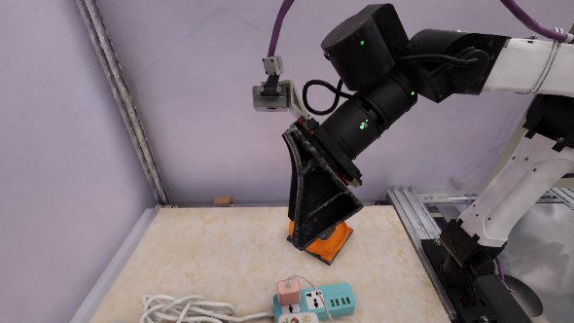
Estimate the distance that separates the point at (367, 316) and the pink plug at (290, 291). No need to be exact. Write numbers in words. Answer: Seven inches.
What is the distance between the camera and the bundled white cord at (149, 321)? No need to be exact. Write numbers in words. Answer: Seventeen inches.
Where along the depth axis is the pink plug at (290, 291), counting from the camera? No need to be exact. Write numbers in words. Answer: Eighteen inches.
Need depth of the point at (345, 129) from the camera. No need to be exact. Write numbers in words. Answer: Ten inches.
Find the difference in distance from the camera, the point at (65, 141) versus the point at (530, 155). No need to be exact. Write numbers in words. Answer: Five inches.
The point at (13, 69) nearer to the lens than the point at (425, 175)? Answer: Yes.
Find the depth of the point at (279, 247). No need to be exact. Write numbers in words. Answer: Twenty-five inches.
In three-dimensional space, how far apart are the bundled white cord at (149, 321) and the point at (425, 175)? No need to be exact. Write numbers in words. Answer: Thirty-one inches.
